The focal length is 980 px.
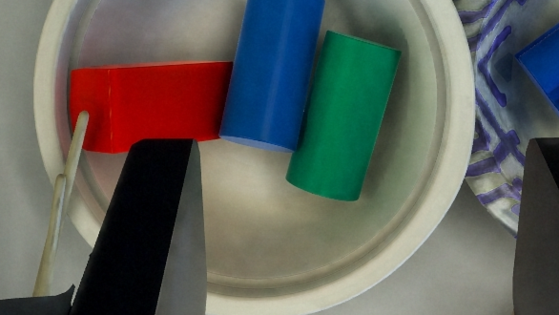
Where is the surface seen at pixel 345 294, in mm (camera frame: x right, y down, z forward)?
(23, 47, 341)

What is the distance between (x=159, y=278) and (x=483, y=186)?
0.933 feet

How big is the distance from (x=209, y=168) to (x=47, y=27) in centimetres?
9.1

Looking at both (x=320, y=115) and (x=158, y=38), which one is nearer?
(x=320, y=115)

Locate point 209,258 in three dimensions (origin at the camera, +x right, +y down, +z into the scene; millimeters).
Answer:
(-26, 37, 366)

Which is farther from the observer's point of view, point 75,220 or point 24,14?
point 24,14

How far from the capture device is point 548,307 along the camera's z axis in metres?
0.094

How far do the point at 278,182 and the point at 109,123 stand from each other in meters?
0.086

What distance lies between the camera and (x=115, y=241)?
0.270 feet

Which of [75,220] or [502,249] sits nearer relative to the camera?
[75,220]

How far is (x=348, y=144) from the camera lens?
0.356m

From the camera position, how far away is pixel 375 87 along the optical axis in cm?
35.4

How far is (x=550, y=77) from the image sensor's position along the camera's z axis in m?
0.341

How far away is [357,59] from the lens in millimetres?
350

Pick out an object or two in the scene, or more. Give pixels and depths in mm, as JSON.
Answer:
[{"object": "thin rod", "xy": [69, 165], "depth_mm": 338}, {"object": "green block", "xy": [346, 84], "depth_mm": 352}, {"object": "blue block", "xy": [268, 95], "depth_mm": 351}]

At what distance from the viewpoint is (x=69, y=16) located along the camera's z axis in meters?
0.342

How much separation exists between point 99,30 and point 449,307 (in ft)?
0.578

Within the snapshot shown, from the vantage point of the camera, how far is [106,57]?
369mm
